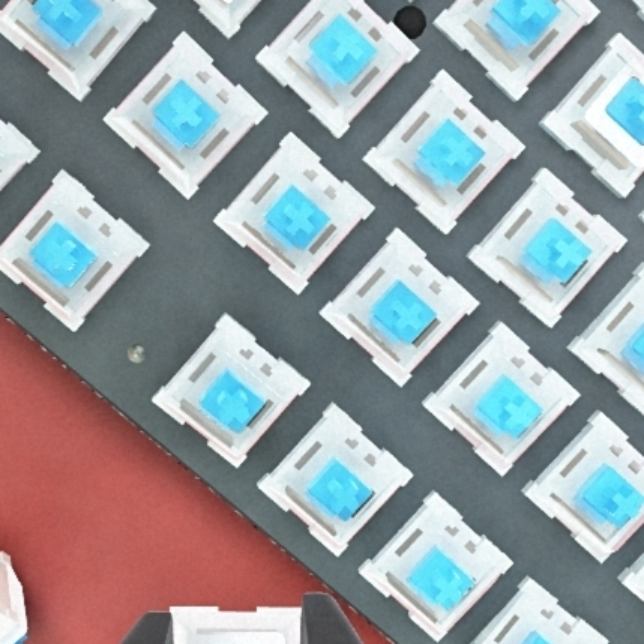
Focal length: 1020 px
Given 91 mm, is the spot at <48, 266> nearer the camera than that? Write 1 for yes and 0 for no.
0
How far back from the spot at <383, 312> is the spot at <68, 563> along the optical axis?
31 mm
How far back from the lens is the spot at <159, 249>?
135 mm
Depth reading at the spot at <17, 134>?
130 mm
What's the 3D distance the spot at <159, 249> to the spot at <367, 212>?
28 mm
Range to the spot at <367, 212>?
135 mm
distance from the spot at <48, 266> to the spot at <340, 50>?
44 mm
